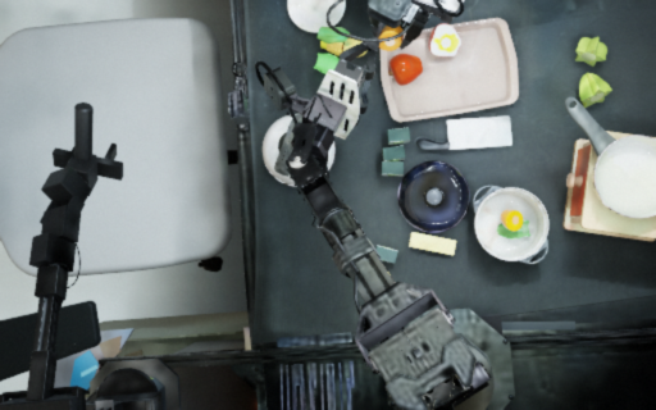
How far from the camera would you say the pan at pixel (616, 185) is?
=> 102.5 centimetres.
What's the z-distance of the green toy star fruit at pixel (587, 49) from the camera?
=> 111.0 centimetres.
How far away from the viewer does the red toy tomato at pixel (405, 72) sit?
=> 113.9 centimetres.
